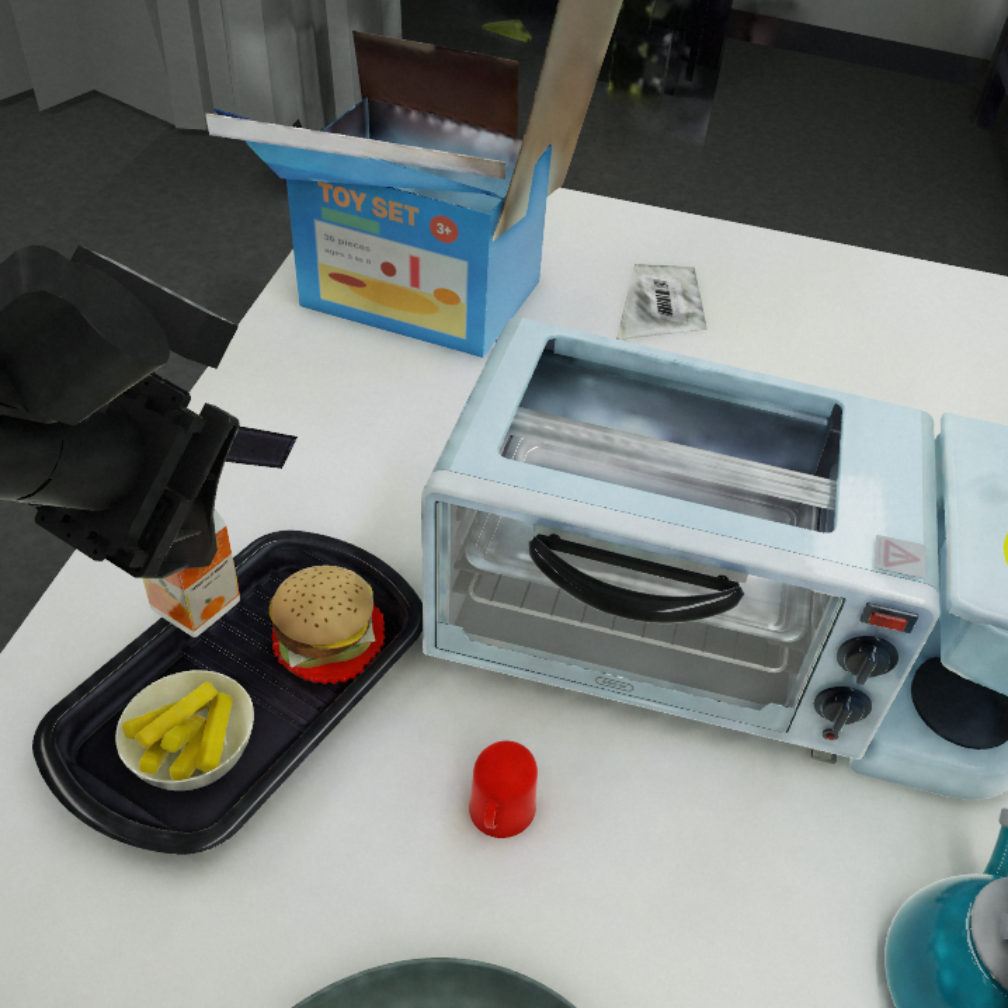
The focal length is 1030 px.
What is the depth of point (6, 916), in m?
0.60
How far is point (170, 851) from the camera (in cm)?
61.0
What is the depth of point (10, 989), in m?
0.57
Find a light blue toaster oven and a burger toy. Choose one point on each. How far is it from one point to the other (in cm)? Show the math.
Light blue toaster oven: pixel (945, 646), depth: about 63.9 cm
Burger toy: pixel (315, 642), depth: about 69.9 cm
Offset in the image plane: about 40.9 cm
Depth offset = 69.9 - 63.9 = 6.0 cm
Distance = sqrt(offset in the image plane^2 + depth offset^2) = sqrt(40.9^2 + 6.0^2) = 41.3 cm
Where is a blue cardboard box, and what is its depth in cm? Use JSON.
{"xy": [386, 209], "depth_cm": 93.5}
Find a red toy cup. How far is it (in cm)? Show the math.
Pixel: (506, 785)
Edges: (472, 787), (536, 790)
Size in the image = sqrt((536 - 472)^2 + (790 - 787)^2) = 64 px
Physical size: about 4.0 cm
Depth = focal length * physical size / size in the image = 1030 * 4.0 / 64 = 64.4 cm
